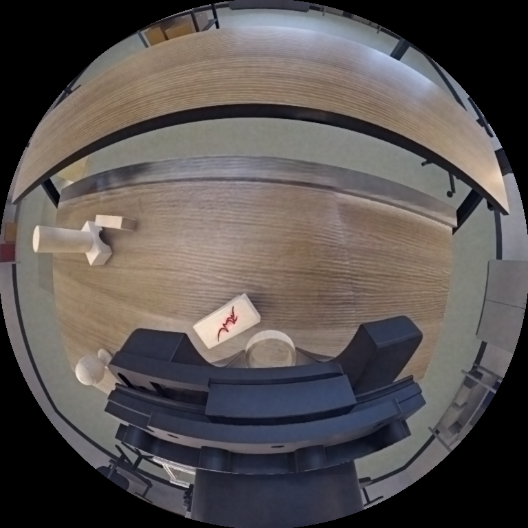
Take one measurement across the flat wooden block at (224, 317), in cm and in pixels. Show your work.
Actual span ≈ 2.9 cm
Edges: (218, 308), (235, 335)
Span in pixels = sqrt((235 - 218)^2 + (335 - 308)^2) = 32 px
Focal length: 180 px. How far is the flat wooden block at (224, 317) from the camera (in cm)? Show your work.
Distance from the camera = focal length * actual span / span in pixels = 180 * 2.9 / 32 = 16.3 cm
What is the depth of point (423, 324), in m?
0.208
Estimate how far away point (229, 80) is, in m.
0.070
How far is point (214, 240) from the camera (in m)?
0.204
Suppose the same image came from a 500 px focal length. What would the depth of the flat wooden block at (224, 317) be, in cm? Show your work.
Distance from the camera = focal length * actual span / span in pixels = 500 * 2.9 / 32 = 45.3 cm
